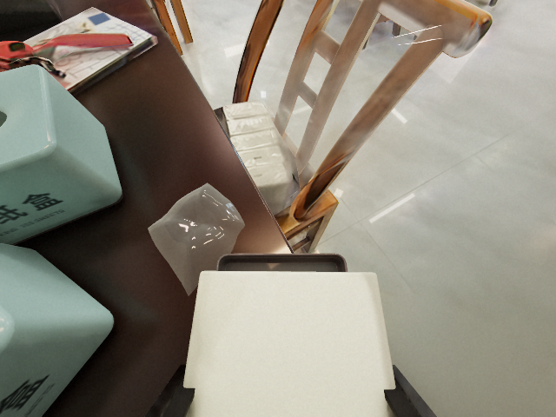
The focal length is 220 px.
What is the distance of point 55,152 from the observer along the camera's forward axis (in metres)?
0.153

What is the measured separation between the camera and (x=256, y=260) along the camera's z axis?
0.192 meters

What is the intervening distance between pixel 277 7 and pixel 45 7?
0.397 meters

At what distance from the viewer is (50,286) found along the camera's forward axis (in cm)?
15.2

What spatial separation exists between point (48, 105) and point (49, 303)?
0.143m

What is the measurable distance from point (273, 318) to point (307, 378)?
0.028 meters

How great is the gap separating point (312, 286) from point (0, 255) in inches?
8.16

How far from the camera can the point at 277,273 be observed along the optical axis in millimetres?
115

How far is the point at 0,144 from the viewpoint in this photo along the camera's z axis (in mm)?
149

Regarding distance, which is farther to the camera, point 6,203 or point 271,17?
point 271,17

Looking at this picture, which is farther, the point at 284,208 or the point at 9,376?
the point at 284,208

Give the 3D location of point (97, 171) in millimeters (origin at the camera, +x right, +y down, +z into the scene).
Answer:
(-152, -31, 188)

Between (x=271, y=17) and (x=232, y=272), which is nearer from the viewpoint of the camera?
(x=232, y=272)

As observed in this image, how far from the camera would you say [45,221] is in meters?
0.189

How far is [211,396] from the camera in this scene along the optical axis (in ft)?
0.309

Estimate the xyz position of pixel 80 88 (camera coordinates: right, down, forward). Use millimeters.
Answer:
(-249, -152, 281)

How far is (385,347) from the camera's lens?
0.331ft
